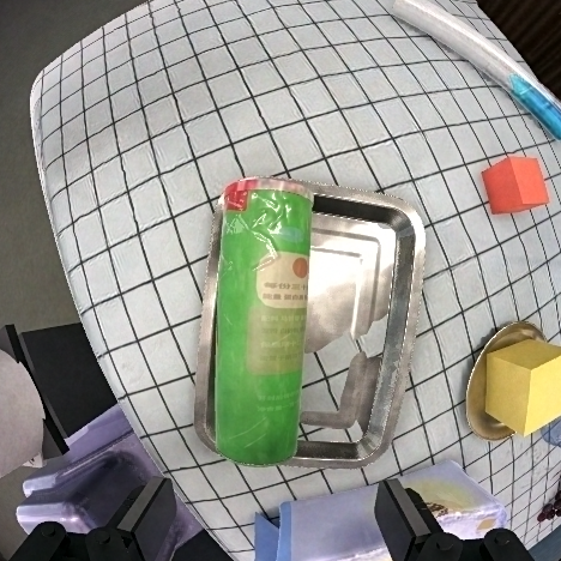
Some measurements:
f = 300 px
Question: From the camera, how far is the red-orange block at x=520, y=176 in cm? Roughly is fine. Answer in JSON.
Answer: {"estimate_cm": 20}

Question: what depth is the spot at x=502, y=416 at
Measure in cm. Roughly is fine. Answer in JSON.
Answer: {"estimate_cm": 21}

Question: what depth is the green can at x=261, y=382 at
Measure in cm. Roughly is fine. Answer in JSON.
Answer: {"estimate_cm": 18}

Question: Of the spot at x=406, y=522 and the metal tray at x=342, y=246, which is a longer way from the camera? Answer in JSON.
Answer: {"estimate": "metal tray at x=342, y=246"}

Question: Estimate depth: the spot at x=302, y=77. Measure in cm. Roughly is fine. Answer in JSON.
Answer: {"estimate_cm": 26}

